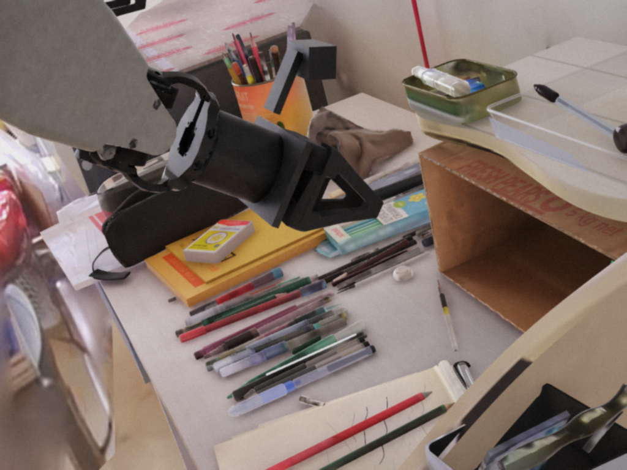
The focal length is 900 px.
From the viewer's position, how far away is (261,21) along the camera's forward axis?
1.553 meters

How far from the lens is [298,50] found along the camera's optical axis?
66.7 centimetres

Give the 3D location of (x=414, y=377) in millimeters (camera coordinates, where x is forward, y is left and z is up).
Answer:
(729, -82, -115)

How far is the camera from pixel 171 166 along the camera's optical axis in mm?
665

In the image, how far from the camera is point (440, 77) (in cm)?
77.1

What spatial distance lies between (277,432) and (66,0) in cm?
37.0

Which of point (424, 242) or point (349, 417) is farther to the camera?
point (424, 242)

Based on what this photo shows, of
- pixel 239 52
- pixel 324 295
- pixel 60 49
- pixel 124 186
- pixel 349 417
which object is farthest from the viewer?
pixel 239 52

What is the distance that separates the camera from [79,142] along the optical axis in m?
0.552

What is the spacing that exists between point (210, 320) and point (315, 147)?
0.976 feet

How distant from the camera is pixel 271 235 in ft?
3.327

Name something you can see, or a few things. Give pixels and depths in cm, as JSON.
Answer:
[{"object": "dark green pencil", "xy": [335, 465], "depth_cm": 65.3}, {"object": "clear plastic tray", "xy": [533, 117], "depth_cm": 71.0}, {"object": "clear cylinder", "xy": [449, 86], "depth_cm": 74.7}, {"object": "black tipped clear pen", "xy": [581, 115], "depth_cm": 65.5}, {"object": "yellow rectangular slab", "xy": [195, 292], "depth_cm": 94.6}]

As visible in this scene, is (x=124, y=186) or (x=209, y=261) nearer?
(x=209, y=261)

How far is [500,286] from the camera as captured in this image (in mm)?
820

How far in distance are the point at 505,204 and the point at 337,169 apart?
0.262 meters

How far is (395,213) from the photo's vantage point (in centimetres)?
98.3

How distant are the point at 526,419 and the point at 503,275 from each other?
30.5cm

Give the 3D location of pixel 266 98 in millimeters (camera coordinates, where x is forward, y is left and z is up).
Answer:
(1238, 65, 187)
